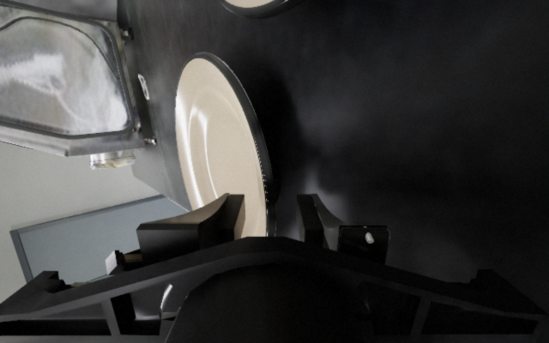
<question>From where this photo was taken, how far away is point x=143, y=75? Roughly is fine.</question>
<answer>It's 0.73 m away.</answer>
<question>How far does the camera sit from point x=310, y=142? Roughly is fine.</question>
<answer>Roughly 0.18 m from the viewpoint.</answer>
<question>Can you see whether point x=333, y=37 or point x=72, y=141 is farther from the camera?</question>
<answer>I'd go with point x=72, y=141.</answer>
